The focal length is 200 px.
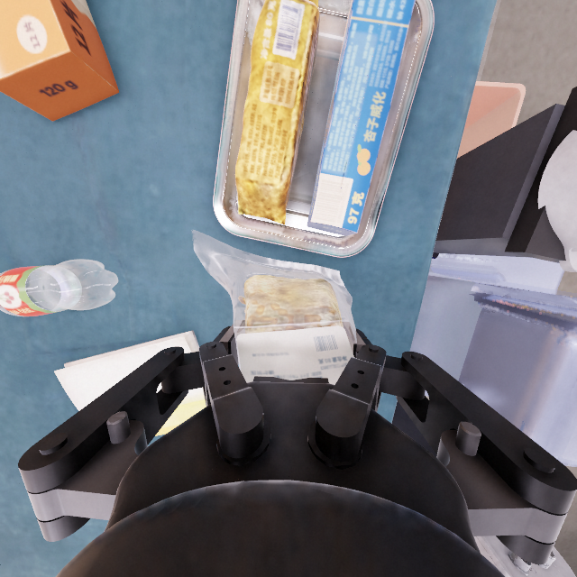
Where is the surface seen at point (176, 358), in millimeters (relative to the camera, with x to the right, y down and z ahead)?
(-53, 33, 95)

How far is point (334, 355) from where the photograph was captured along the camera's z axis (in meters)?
0.112

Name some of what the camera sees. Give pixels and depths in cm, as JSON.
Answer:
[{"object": "clear plastic bottle", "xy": [19, 295], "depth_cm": 21.5}, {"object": "blue long box", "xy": [351, 128], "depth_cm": 17.6}, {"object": "gold wrapped snack packet", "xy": [291, 32], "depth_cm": 16.6}]

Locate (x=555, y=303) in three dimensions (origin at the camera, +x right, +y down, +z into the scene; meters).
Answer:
(0.427, 0.024, 0.323)

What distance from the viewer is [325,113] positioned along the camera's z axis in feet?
0.723

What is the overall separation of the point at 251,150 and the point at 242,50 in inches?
4.33

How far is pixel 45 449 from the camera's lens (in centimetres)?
5.1

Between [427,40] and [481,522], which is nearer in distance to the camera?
[481,522]

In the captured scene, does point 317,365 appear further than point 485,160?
No

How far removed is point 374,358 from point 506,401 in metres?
0.377

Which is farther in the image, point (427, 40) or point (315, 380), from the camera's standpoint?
point (427, 40)

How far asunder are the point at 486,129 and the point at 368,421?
0.967 meters

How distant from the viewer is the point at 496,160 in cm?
27.0

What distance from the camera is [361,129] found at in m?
0.176

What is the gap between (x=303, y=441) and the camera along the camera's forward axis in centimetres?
5.7

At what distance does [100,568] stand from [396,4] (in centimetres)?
30.3

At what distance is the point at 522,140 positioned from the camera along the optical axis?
24.1cm

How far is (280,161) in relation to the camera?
0.185 meters
